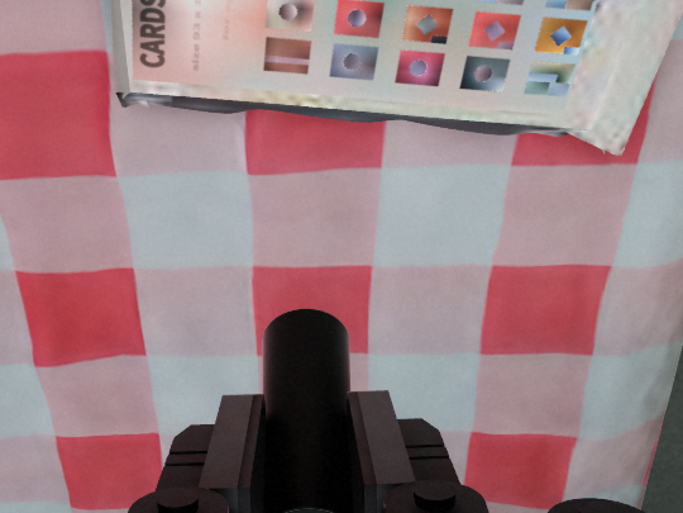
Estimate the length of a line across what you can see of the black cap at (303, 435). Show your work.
Physical span ~ 1.3 cm
Endpoints: (265, 436), (347, 435)
Apparent span = sqrt((347 - 265)**2 + (436 - 435)**2) = 82 px
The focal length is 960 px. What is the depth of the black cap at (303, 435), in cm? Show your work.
Distance from the camera = focal length * physical span / apparent span = 960 * 1.3 / 82 = 15.2 cm
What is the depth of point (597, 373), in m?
0.355
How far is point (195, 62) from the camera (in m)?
0.267
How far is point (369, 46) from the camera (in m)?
0.265
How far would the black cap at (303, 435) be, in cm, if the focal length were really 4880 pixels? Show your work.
Distance from the camera = focal length * physical span / apparent span = 4880 * 1.3 / 82 = 77.4 cm
